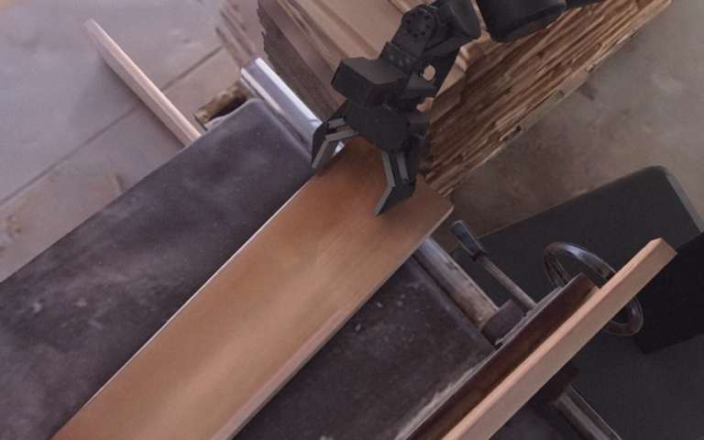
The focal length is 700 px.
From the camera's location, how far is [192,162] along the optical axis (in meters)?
0.85

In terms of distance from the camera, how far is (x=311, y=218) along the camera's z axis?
0.81m

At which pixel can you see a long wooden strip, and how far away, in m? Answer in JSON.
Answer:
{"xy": [533, 379], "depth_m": 0.717}

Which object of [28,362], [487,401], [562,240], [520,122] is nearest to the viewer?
[487,401]

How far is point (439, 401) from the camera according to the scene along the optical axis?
30.08 inches

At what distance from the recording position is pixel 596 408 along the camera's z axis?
1.36m

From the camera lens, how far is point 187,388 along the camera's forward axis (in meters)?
0.74

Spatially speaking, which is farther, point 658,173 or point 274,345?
point 658,173

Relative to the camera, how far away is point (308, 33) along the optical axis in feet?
3.75

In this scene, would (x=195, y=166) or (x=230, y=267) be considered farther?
(x=195, y=166)

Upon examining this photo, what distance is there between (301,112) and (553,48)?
21.45 inches

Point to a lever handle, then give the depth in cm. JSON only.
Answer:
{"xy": [479, 252], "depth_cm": 89.6}

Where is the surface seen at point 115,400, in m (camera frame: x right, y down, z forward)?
(-0.249, 0.190, 0.734)

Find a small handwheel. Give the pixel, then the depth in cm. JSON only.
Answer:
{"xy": [552, 272], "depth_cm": 95.2}

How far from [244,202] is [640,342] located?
93.6 cm

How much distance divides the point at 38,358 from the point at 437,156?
0.74m

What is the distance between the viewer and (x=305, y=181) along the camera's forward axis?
0.85 metres

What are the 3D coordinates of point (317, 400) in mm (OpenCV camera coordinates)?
(-38, 197, 760)

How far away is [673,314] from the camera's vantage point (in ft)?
4.06

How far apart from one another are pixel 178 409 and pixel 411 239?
315 mm
